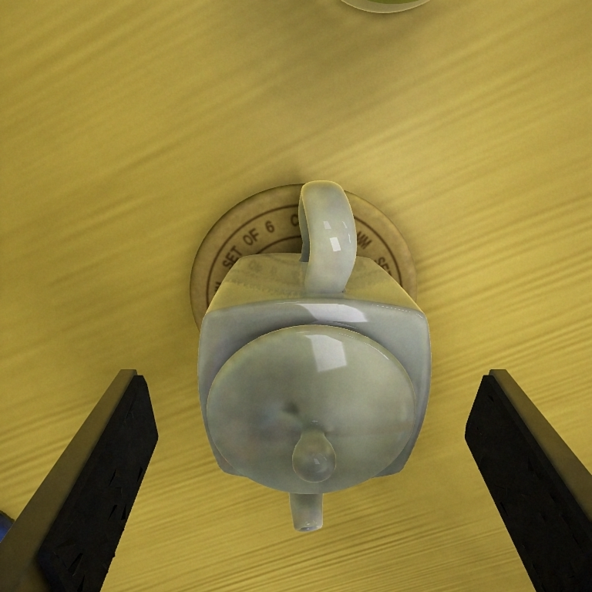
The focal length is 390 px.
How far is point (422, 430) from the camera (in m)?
0.203
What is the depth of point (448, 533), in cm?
23.6
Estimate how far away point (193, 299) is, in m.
0.166
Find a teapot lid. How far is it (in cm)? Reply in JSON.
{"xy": [283, 380], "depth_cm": 9.4}
